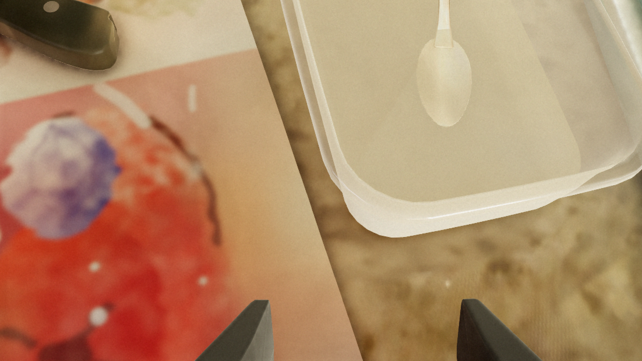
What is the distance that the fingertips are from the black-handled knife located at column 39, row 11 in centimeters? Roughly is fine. around 18 centimetres
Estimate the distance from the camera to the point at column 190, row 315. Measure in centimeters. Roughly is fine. around 18 centimetres
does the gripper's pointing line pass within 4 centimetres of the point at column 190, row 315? no
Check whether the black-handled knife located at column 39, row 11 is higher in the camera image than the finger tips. yes
